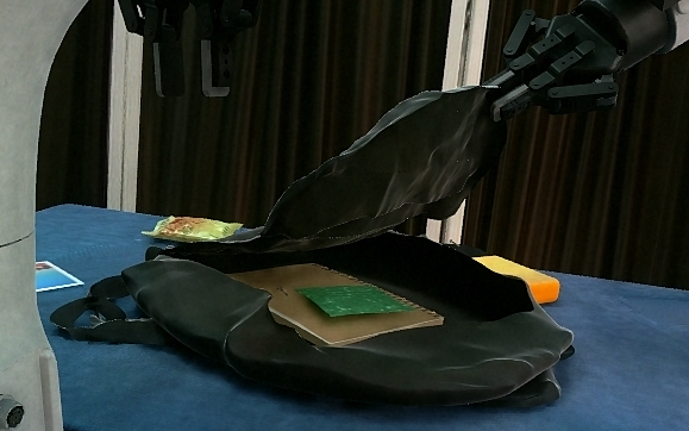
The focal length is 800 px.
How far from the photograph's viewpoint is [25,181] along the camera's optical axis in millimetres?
397

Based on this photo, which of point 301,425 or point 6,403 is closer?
point 6,403

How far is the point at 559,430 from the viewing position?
58.7cm

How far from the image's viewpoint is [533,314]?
0.700m

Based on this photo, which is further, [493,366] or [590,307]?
[590,307]

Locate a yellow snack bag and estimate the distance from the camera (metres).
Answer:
(211, 228), 1.010 metres

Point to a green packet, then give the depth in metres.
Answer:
(369,301), 0.758 metres

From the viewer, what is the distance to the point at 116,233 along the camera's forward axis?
3.336 ft

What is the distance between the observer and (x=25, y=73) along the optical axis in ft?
1.236

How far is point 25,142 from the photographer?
39.1cm

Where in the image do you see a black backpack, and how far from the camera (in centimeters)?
(445, 363), 60.6 centimeters

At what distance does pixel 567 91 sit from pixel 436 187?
0.491ft

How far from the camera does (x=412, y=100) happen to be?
62.9 cm

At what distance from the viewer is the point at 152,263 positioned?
74.4 centimetres

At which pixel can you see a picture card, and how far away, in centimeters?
(57, 280), 80.9 centimeters

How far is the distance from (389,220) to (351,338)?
14.0cm

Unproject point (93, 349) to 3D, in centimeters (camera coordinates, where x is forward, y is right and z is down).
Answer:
(65.3, -20.6, 11.0)

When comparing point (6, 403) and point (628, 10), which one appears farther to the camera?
point (628, 10)

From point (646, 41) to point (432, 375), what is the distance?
1.193ft

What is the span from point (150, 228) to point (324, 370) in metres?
0.552

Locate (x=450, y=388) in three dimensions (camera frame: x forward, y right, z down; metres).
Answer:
(0.579, 0.077, 0.126)
